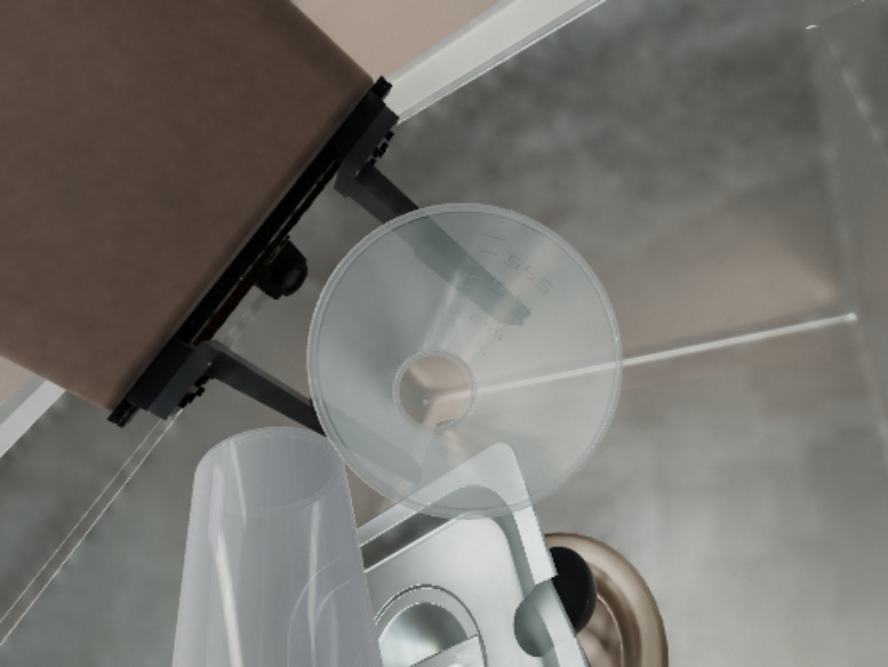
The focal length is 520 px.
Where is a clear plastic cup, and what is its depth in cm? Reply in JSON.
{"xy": [428, 380], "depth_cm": 31.1}
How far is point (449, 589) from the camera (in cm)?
23.7
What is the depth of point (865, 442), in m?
0.229
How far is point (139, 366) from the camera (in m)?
0.158
